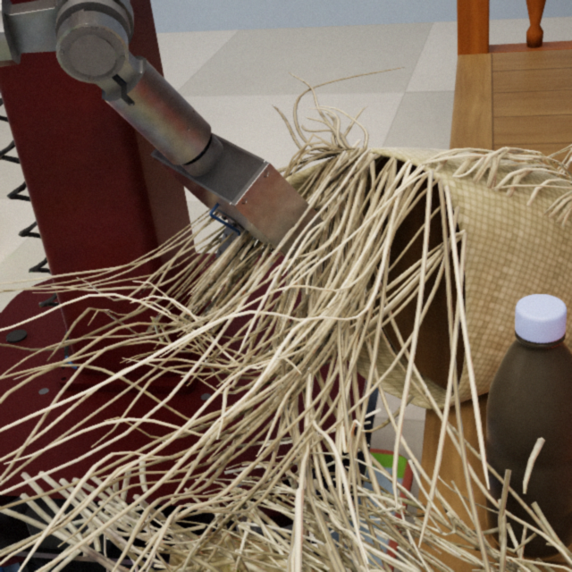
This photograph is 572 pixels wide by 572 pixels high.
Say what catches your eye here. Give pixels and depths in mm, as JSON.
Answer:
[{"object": "pale lavender bottle cap", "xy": [545, 325], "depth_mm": 586}]

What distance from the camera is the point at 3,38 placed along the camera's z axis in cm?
65.0

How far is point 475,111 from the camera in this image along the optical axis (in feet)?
4.86

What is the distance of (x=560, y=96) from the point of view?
58.97 inches

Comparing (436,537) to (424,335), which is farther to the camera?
(424,335)

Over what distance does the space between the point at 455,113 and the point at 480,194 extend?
801 mm

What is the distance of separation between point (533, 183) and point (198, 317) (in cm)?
30.5

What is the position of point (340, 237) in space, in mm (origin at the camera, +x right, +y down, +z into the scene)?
(45, -41, 751)

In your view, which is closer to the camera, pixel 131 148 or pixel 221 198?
pixel 221 198

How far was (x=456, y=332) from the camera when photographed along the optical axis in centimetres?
65.6

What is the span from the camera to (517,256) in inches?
29.13

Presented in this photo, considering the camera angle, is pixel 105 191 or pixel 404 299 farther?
pixel 105 191

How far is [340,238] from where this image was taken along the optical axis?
2.463 feet

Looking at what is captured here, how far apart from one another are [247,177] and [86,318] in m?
0.43

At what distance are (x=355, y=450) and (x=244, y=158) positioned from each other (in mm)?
242

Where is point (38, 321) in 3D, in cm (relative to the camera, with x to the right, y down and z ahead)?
(-34.2, 4.9, 124.5)

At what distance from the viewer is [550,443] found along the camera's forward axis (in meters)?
0.61

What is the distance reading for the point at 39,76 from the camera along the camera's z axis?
902 millimetres
